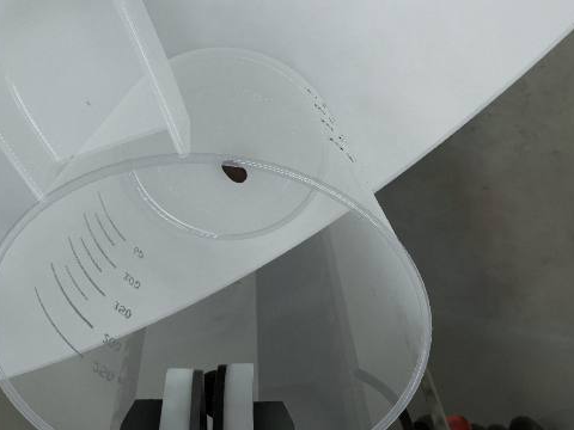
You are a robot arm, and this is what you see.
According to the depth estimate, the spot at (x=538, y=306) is 121 cm from the camera.
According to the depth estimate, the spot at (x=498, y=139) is 101 cm from the camera.
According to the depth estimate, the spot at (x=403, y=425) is 42 cm from the camera.
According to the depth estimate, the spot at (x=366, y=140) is 18 cm from the camera.
